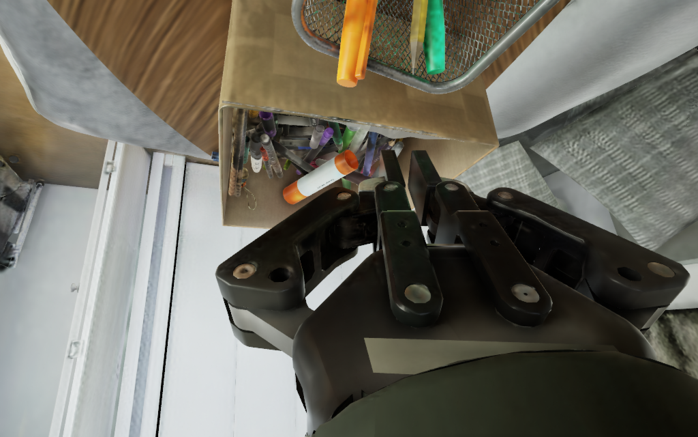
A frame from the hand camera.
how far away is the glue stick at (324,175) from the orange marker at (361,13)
9.0 inches

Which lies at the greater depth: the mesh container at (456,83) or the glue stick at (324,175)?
The glue stick

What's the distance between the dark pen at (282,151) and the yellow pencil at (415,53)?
7.7 inches

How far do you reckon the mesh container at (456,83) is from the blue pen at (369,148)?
6.5 inches

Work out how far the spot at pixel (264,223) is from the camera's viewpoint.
15.8 inches

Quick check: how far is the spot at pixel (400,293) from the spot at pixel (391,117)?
6.6 inches

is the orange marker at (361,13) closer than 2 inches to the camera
No

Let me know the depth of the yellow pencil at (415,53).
6.4 inches

